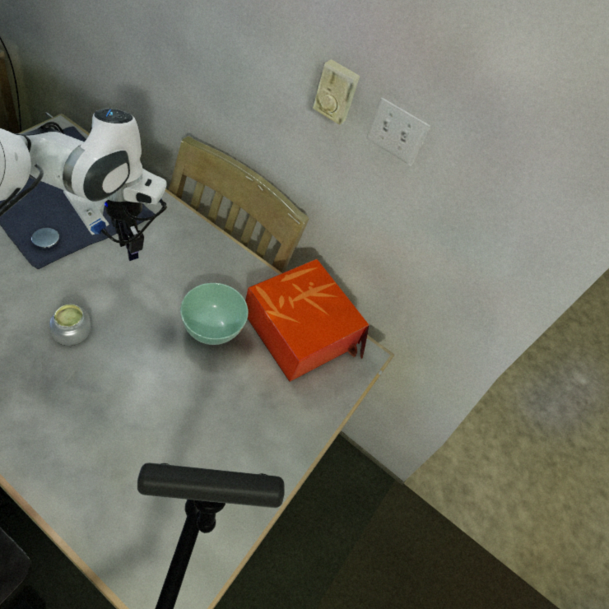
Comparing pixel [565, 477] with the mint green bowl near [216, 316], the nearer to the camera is the mint green bowl near [216, 316].
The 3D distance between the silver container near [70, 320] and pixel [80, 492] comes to 0.35 m.
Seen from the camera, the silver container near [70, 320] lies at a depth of 1.18 m.
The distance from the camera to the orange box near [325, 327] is 1.25 m.
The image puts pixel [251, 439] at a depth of 1.18 m.
